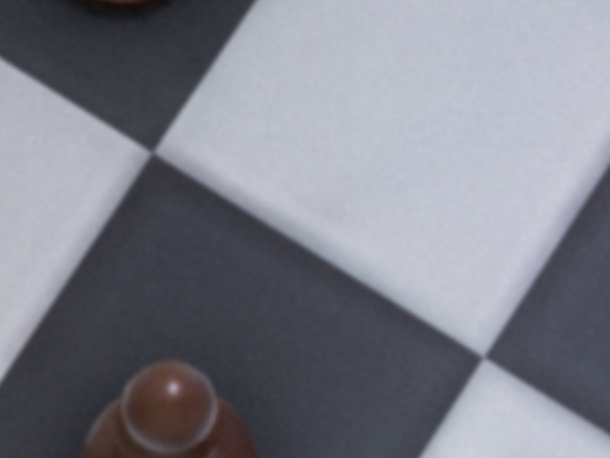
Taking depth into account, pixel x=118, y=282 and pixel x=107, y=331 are 0.5 cm apart.
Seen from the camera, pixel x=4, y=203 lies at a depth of 57.0 cm.
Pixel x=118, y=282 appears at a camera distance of 56.8 cm.
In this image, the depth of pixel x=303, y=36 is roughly 57.6 cm.
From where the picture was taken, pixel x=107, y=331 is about 56.6 cm away.
